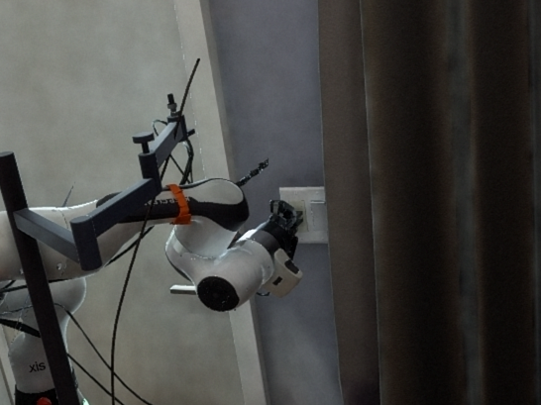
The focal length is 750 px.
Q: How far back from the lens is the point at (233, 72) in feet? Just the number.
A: 4.9
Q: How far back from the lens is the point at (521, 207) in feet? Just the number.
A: 4.3
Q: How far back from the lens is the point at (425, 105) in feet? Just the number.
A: 4.3
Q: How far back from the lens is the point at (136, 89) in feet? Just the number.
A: 5.5
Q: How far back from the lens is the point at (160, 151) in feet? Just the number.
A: 3.3
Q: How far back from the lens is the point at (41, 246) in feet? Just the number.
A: 3.5
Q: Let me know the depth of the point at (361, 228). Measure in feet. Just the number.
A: 4.8
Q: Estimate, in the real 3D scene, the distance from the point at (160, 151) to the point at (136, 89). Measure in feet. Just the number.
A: 2.4
